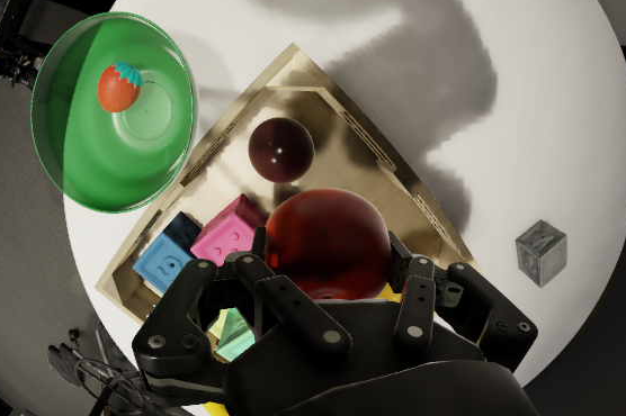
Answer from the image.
Edge to edge, how wide is the dark plum @ [286, 160] in centimetres? Format: JSON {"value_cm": 5.1}
